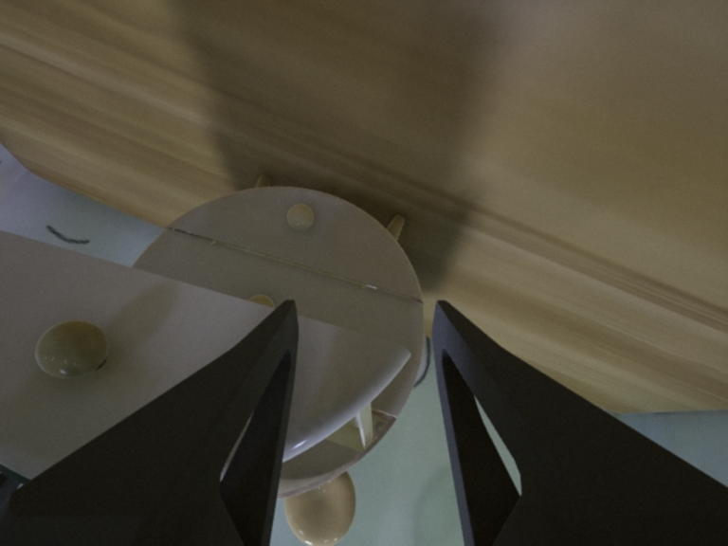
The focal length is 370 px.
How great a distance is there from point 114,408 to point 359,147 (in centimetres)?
22.3

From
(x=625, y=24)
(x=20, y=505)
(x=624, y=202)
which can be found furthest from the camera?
(x=624, y=202)

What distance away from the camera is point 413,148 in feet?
0.853

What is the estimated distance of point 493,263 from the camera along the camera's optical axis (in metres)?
0.347

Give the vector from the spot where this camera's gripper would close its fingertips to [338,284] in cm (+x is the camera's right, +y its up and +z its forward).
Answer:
(-1.9, 0.5, 15.5)

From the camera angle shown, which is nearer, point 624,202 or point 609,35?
point 609,35

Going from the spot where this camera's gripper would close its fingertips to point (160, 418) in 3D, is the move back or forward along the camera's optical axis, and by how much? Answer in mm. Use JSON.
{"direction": "back", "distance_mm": 60}

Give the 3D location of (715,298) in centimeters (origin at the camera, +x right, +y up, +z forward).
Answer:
(27.0, -1.9, 28.4)

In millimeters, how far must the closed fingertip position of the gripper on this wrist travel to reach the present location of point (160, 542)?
80

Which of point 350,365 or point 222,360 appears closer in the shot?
point 222,360

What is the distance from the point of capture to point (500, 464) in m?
0.092

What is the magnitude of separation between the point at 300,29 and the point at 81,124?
320 mm

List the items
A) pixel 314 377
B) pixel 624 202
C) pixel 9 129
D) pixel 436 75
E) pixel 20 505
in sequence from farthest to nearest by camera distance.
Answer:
pixel 9 129
pixel 624 202
pixel 436 75
pixel 314 377
pixel 20 505

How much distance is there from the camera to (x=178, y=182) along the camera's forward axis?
42.9 cm

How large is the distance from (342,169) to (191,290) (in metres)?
0.190

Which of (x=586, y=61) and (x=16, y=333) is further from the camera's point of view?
(x=586, y=61)

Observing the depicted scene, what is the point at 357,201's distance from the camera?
338mm

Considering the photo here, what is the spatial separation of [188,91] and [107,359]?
0.782ft

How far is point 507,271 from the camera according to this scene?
35.1 cm

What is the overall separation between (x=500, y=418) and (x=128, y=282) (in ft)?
0.496

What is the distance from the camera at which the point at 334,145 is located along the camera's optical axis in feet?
0.937

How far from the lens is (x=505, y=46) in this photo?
0.601ft

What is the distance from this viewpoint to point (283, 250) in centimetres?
28.0

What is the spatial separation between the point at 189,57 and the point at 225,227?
0.395ft

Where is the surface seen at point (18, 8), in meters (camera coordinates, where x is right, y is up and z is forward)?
(-0.259, 0.199, 0.277)

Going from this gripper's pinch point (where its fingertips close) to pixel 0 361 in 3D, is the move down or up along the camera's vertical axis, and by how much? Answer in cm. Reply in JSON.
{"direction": "down", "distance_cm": 1.9}

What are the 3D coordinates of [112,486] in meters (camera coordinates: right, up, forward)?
(-0.030, -0.026, 0.045)
